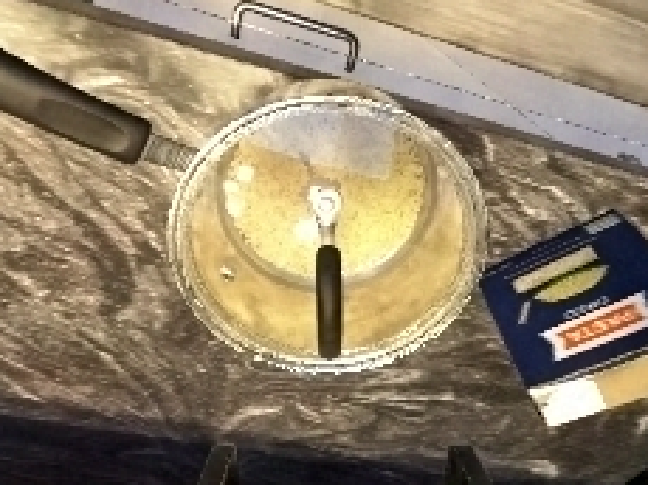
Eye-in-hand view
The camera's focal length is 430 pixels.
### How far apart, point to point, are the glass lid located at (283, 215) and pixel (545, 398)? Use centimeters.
19.7 centimetres.

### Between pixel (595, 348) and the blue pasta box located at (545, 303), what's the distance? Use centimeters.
5.3 centimetres.

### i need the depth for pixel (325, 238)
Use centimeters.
20.7 centimetres.

